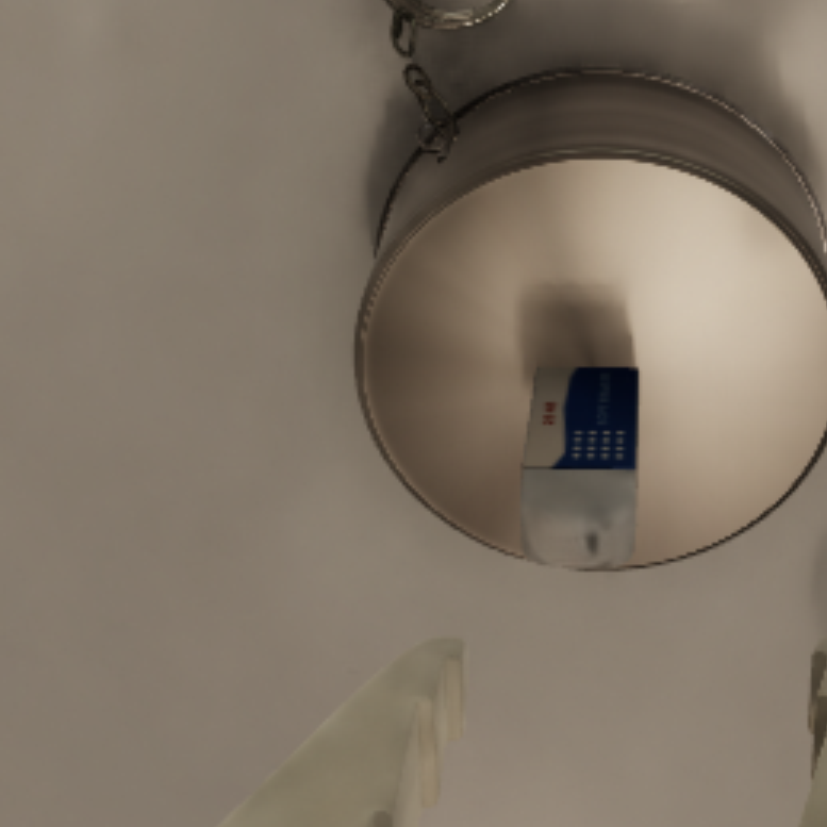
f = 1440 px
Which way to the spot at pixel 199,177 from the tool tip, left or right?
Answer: left
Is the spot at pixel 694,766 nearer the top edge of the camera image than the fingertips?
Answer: no
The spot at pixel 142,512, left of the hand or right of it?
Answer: left
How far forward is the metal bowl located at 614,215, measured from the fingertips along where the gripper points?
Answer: approx. 5.7 centimeters
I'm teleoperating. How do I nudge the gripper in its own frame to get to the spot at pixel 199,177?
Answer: left 6.8 centimeters, up 3.3 centimeters and forward 9.3 centimeters
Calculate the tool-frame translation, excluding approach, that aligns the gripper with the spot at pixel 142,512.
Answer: left 8.9 centimeters and down 3.6 centimeters
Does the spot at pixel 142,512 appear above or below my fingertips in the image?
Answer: above
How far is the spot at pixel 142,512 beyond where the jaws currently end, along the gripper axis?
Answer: approx. 10.5 centimeters
